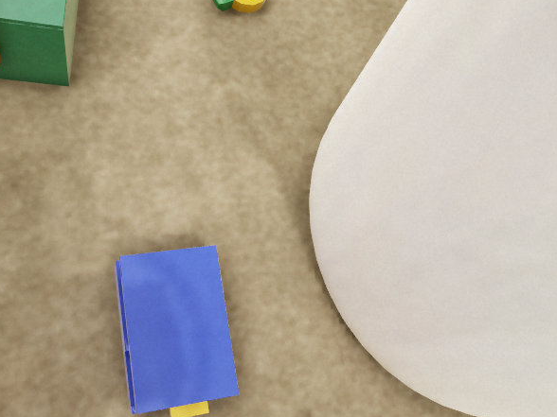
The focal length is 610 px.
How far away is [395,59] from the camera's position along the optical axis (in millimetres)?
216

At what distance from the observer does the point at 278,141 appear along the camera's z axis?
336 mm

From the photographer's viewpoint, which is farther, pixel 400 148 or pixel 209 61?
pixel 209 61

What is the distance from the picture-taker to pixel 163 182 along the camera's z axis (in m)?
0.311

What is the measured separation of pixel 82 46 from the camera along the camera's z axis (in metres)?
0.321

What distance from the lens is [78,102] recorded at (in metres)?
0.311

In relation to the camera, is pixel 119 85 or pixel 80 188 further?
pixel 119 85

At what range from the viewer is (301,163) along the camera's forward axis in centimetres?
33.6

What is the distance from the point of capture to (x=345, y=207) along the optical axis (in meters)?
0.262

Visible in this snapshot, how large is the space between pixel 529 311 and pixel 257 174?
18.2cm

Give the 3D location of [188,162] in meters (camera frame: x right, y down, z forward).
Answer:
(-0.047, -0.025, 0.318)

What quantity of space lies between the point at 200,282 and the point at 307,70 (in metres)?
0.151

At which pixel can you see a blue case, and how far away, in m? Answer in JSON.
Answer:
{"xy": [182, 351], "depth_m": 0.259}

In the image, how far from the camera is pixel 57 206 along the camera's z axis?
293 millimetres

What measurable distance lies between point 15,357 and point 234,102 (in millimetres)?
170

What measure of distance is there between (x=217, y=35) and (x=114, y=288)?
0.507ft

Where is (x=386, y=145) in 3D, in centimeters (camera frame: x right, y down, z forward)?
(3.8, -2.3, 21.6)

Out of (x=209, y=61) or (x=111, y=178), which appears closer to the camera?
(x=111, y=178)
